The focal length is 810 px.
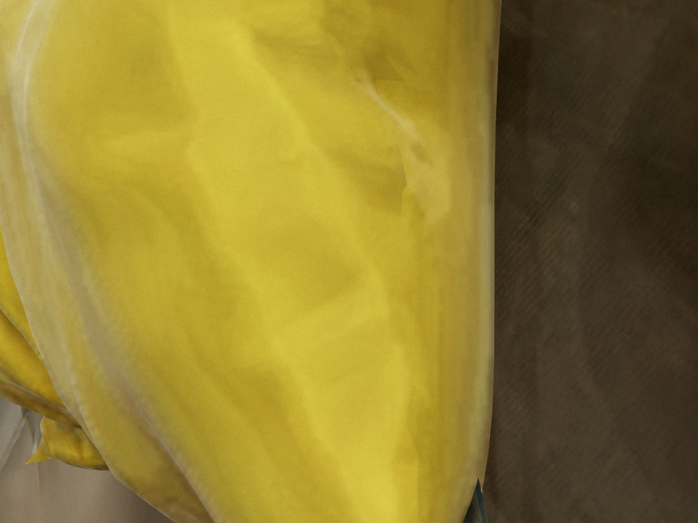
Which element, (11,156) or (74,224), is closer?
(74,224)

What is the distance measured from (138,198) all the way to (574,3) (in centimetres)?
30.4

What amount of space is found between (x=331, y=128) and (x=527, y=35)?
0.292 metres

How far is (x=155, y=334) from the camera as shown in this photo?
12.9 centimetres

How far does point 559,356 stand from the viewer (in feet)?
1.115

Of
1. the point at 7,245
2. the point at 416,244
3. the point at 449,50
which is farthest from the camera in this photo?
the point at 7,245

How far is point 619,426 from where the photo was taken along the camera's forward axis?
1.017 feet

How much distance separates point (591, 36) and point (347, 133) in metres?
0.266

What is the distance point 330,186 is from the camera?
0.425ft

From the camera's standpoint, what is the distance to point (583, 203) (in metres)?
0.346

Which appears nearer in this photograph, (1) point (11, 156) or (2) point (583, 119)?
(1) point (11, 156)

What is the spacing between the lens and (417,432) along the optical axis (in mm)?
118

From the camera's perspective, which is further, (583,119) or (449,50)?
(583,119)

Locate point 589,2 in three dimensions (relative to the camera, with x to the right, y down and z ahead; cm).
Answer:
(11.0, -11.9, 37.0)

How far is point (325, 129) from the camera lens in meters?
0.134

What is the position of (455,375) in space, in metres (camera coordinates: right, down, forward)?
(0.017, 0.018, 0.130)

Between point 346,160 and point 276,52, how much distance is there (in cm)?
2.4

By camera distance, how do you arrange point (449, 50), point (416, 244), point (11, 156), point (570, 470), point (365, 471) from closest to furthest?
1. point (365, 471)
2. point (416, 244)
3. point (449, 50)
4. point (11, 156)
5. point (570, 470)

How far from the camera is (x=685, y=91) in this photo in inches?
12.55

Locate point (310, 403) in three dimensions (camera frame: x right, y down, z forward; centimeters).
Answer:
(-0.6, 2.1, 11.8)

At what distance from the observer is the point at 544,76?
38.2 cm

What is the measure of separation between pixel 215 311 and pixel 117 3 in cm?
6.2
